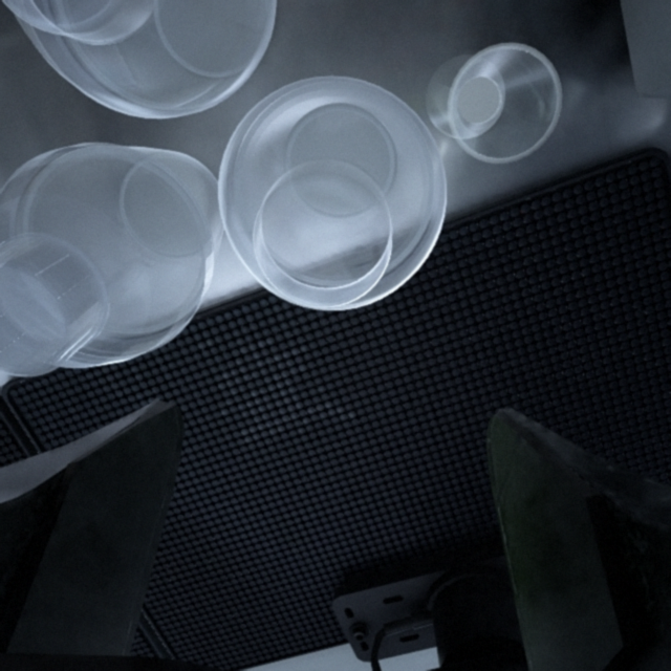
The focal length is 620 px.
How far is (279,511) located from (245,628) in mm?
120

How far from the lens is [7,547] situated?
0.269ft

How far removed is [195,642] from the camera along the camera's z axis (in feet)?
1.672

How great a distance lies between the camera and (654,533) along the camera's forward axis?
74 mm

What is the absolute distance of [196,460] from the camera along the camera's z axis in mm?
443

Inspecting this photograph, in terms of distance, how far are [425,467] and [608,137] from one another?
0.239 metres

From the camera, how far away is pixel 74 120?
0.364 metres

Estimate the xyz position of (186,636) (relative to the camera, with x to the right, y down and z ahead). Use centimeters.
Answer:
(-12.1, 24.5, 50.7)

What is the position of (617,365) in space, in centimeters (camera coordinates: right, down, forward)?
(18.1, 1.9, 40.2)

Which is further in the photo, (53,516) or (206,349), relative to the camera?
(206,349)

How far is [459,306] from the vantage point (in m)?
0.394

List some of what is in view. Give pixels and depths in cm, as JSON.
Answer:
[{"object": "clear container", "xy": [367, 206], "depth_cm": 18.3}, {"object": "small clear measuring cup", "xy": [462, 93], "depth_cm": 30.7}]

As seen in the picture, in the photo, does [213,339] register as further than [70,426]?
No

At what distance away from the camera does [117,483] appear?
0.367 feet

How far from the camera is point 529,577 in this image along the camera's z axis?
0.118 m

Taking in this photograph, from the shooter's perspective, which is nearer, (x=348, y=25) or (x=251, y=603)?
(x=348, y=25)

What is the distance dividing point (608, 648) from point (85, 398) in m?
0.400

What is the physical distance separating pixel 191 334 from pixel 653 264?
291 mm
